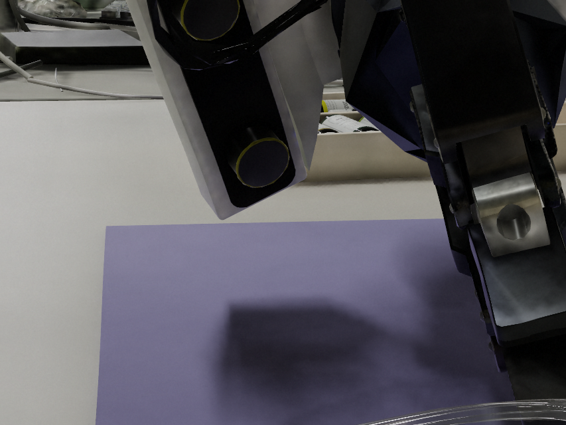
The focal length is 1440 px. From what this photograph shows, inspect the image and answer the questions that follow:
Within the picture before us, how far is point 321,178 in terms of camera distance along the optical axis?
2.574 ft

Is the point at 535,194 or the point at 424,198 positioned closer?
the point at 535,194

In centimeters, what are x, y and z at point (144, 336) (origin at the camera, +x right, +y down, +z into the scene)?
(-4.7, 4.2, 48.6)

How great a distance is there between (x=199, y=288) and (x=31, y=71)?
0.85 metres

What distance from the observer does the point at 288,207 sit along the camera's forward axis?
0.72 metres

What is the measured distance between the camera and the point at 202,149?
495 millimetres

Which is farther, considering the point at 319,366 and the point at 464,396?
the point at 319,366

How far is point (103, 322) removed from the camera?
502 mm

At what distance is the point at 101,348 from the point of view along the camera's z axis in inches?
18.58

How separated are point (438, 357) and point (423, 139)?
0.10 meters

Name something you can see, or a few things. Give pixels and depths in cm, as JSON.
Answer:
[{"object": "flat black box", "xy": [54, 48], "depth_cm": 141.6}]

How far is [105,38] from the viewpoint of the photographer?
1.50 m

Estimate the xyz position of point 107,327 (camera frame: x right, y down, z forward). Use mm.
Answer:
(-61, 39, 497)

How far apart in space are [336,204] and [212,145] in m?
0.24

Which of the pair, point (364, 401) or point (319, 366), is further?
point (319, 366)

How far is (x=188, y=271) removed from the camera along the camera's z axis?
1.890 ft

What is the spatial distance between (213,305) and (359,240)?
125 millimetres

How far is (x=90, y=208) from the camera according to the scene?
713 mm
